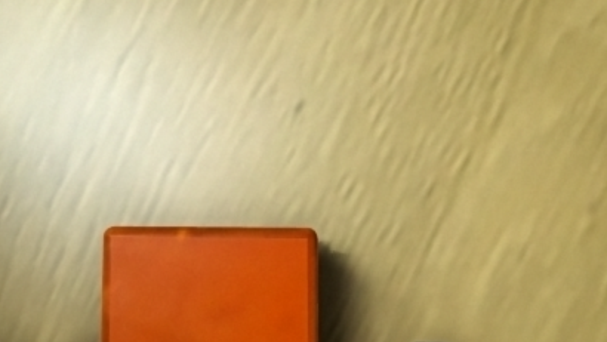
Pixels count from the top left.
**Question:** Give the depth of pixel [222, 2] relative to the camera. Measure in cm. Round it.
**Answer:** 16

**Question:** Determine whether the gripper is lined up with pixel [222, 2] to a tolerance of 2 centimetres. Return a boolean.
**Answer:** false

